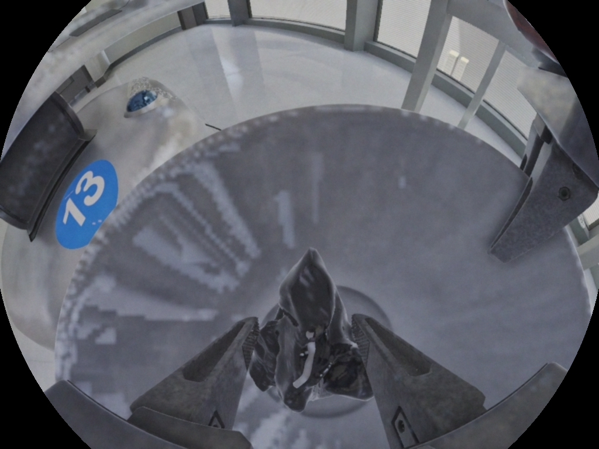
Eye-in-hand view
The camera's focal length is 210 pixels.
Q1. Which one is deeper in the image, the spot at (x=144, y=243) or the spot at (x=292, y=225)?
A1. The spot at (x=292, y=225).

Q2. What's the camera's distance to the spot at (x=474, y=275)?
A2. Approx. 10.1 cm.

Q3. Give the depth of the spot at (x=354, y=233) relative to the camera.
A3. Approx. 13.8 cm.

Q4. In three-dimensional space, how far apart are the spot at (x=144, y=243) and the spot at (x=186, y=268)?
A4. Approx. 2.9 cm.

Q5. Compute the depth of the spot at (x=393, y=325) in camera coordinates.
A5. Approx. 23.5 cm.

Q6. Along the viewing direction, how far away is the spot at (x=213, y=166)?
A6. Approx. 6.1 cm.

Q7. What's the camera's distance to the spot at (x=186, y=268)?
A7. Approx. 8.3 cm.

